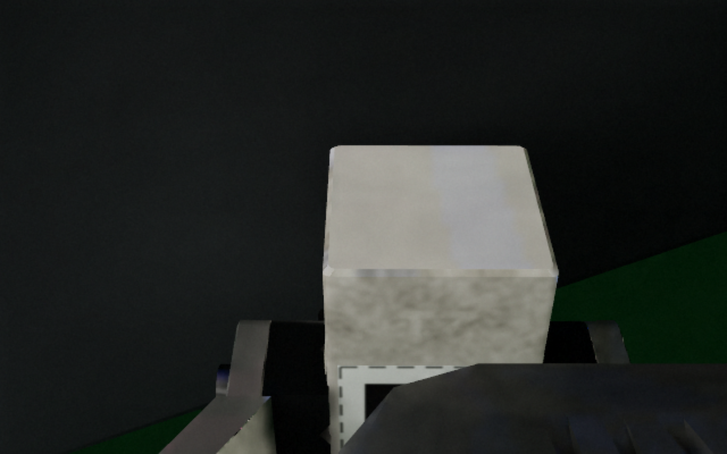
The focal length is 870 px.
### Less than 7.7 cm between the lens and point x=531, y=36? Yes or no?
no

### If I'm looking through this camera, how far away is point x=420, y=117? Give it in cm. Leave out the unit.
16.4

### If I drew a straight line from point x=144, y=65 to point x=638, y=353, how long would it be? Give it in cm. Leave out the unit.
41.0

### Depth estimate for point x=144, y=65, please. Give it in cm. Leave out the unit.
15.7

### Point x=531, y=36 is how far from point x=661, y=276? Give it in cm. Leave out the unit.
40.8

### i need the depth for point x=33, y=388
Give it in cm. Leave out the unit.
21.1

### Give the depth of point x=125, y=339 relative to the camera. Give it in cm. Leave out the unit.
20.1

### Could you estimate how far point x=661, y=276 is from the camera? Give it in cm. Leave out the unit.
52.7

